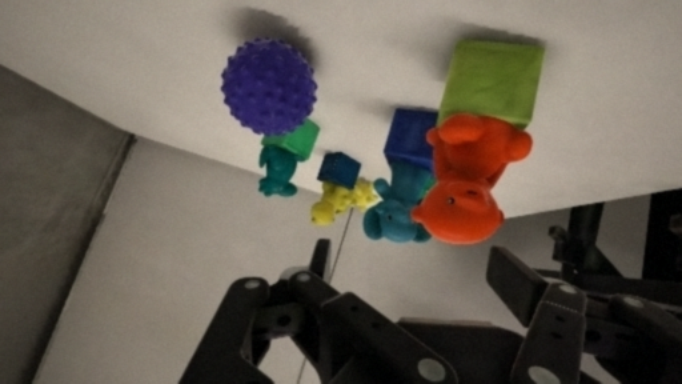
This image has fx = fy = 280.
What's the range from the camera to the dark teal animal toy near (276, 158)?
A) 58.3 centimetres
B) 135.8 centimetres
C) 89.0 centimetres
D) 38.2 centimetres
D)
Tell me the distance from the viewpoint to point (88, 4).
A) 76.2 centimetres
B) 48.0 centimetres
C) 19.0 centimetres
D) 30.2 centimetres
D)
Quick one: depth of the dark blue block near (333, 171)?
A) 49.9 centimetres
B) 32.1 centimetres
A)
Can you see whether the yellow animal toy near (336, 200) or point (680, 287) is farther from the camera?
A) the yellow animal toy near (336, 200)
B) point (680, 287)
A)
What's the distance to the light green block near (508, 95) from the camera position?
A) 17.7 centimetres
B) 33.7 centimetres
A)
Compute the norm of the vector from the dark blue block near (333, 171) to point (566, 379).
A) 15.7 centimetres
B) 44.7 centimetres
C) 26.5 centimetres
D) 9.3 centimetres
B)
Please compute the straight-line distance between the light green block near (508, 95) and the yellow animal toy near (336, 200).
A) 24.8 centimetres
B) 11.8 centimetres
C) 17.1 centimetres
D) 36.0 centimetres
D)
